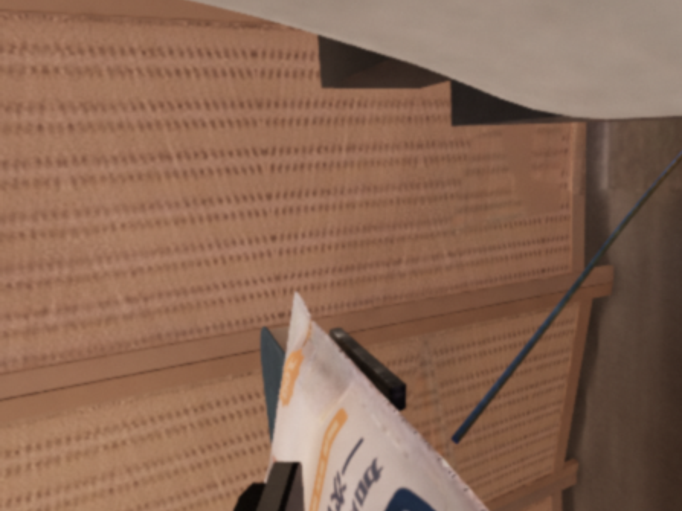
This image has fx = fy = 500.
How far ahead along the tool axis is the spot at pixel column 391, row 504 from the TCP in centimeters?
2.1 centimeters
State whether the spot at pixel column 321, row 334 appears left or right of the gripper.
left
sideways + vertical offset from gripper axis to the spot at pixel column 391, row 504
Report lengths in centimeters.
0.2 centimeters left, 2.1 centimeters down
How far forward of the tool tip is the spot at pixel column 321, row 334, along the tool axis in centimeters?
14.2 centimeters
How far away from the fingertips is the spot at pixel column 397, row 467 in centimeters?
3.3 centimeters
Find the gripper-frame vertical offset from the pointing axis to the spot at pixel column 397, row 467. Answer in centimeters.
1.4 centimeters down
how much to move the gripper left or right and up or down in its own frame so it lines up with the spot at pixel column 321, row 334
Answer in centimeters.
4.0 centimeters left, 1.7 centimeters down
